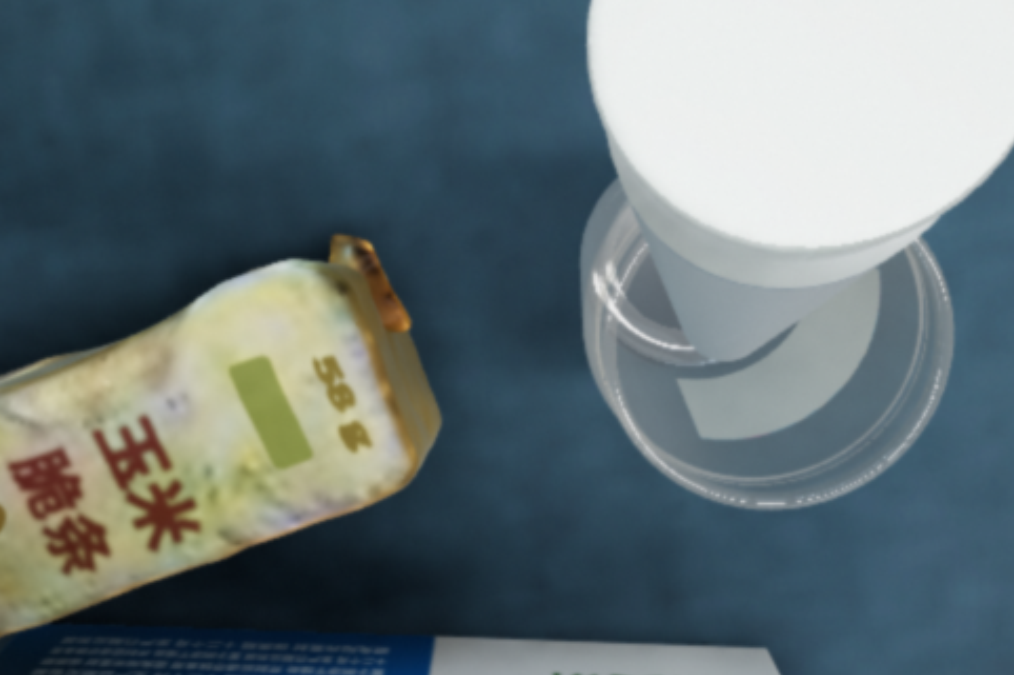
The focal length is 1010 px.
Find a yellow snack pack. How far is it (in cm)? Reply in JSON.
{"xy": [295, 413], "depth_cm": 22.2}
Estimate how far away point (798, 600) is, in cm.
27.6
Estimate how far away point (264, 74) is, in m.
0.255
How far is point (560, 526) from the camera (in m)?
0.276
